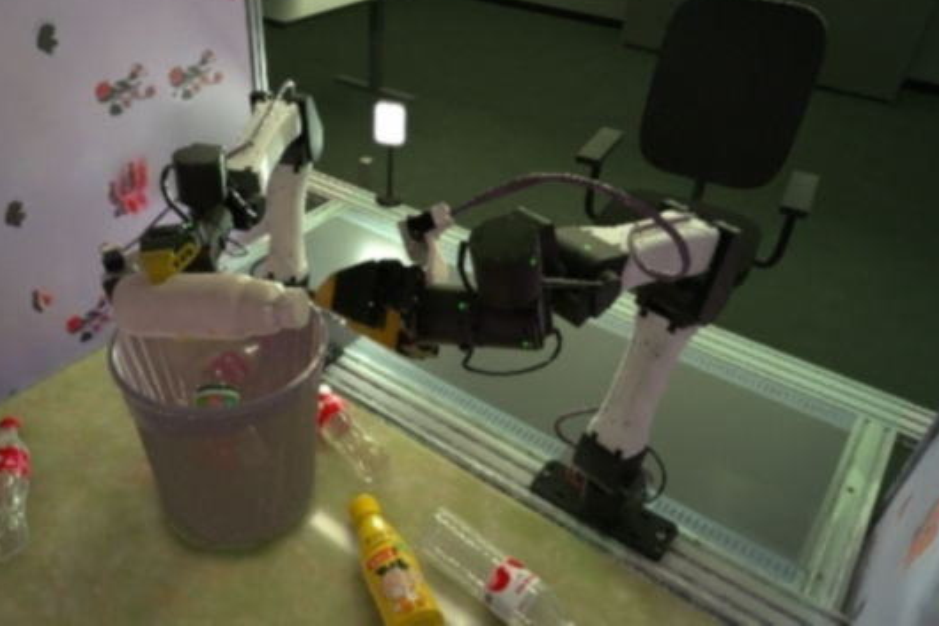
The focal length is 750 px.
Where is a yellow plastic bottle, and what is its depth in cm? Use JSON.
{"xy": [408, 598], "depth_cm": 86.8}
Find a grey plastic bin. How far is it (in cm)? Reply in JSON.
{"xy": [213, 508], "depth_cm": 93.1}
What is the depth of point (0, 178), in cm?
115.4
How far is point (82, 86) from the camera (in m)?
1.20
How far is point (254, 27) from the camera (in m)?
1.45
